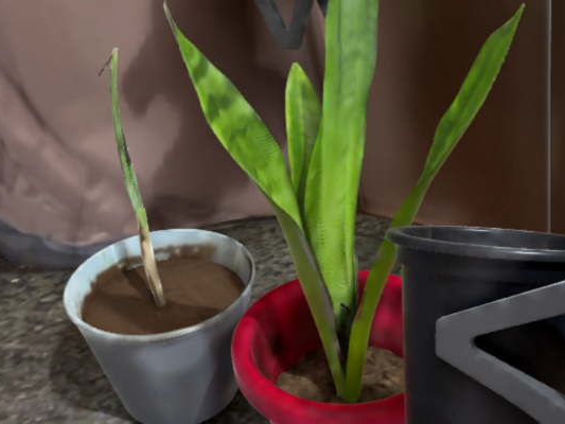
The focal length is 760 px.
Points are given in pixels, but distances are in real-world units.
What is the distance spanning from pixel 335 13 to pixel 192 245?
263 mm

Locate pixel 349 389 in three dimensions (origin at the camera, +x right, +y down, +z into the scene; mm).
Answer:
(43, 115, 492)

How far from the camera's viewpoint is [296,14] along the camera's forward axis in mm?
509

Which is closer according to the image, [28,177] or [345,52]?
[345,52]

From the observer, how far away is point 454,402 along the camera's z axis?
30.0 centimetres

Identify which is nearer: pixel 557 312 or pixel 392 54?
pixel 557 312

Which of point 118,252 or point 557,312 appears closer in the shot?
point 557,312

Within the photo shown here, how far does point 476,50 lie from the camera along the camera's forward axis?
2.274 ft

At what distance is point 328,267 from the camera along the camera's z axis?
48.1 centimetres

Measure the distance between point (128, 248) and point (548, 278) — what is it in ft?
1.34

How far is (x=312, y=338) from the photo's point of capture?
541mm

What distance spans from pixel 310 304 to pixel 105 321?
18.2cm

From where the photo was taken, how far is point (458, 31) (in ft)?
2.27

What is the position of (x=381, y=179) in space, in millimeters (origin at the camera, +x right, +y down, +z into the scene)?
(105, -34, 809)

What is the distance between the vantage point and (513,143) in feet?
2.36

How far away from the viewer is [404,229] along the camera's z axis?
345 mm

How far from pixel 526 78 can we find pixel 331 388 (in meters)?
0.35

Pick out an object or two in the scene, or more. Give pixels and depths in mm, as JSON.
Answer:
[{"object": "green snake plant", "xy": [329, 149], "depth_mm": 453}, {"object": "sprout", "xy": [153, 270], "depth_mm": 570}]
